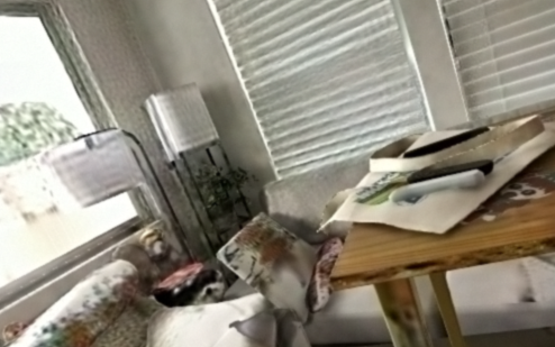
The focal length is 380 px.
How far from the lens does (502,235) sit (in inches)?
12.18

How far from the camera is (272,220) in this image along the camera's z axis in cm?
174.6

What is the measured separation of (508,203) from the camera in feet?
1.186

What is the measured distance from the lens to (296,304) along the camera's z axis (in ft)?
4.288

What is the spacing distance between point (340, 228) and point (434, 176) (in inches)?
53.12

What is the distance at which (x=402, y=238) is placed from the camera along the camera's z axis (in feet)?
1.250

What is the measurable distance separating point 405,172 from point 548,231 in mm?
310

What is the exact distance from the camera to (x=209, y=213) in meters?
2.032

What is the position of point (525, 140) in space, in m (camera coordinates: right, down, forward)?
(0.327, -0.040, 0.468)

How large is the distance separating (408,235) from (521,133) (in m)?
0.233

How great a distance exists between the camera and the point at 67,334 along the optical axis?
129.5 cm

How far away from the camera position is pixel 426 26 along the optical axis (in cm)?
157.4

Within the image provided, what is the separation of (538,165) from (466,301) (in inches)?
30.10

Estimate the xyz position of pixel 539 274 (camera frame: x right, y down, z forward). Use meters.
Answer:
(0.762, 0.296, 1.009)
